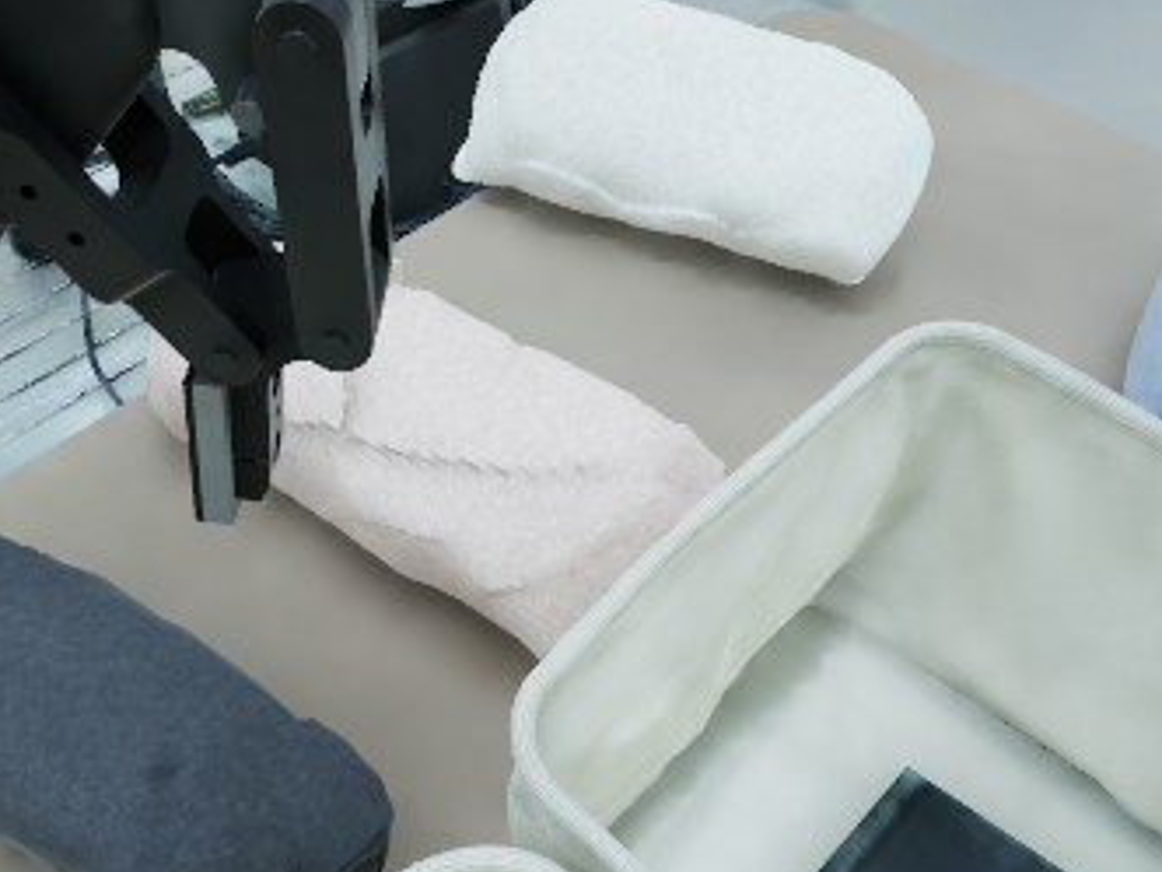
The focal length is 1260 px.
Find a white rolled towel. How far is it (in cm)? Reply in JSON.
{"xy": [561, 82], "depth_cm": 58.7}
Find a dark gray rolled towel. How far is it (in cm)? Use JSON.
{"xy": [194, 866], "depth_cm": 34.3}
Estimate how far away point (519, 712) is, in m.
0.301
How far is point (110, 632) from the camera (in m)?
0.395
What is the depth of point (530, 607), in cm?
42.8
